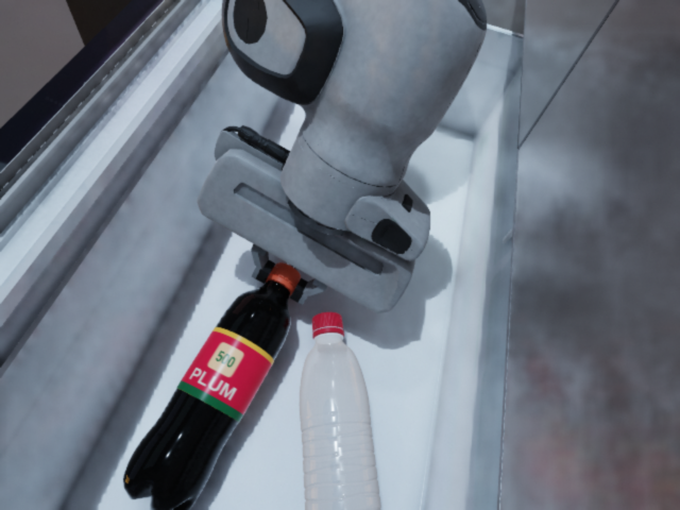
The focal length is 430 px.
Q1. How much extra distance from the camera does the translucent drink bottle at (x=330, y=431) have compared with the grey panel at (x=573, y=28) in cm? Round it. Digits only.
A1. 10

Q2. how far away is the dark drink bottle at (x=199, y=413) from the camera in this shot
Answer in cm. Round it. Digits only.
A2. 34

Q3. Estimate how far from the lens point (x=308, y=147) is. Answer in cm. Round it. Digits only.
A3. 30

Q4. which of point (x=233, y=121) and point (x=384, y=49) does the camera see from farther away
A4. point (x=233, y=121)

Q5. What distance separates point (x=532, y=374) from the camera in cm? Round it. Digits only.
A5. 18

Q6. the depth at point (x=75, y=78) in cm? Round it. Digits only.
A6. 30

